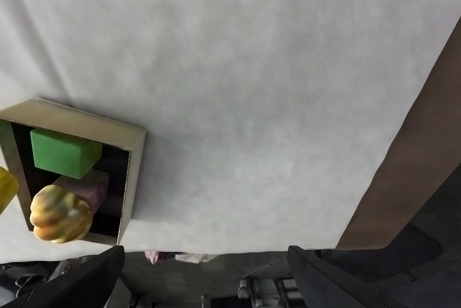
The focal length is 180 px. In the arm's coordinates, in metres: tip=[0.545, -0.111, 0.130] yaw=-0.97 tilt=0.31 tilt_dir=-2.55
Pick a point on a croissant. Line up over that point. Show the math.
Croissant: pixel (49, 216)
Spot straight below the gripper: (207, 113)
Offset right in the picture ≈ -0.210 m
Offset up in the picture ≈ -0.103 m
Picture right, in the arm's axes = (cos(yaw), sin(yaw)) = (cos(-0.97), sin(-0.97)) = (0.565, -0.825)
Picture up, in the arm's axes = (-sin(yaw), cos(yaw)) = (0.825, 0.565)
Move = offset right × picture right + offset up × picture up = -0.210 × (0.565, -0.825) + (-0.103) × (0.825, 0.565) = (-0.204, 0.115) m
New position = tip + move = (0.545, -0.111) + (-0.204, 0.115) = (0.341, 0.004) m
Length of the move = √((-0.204)² + 0.115²) = 0.234 m
Lined up before the move (within 0.02 m)? 0.234 ≥ 0.02, so no
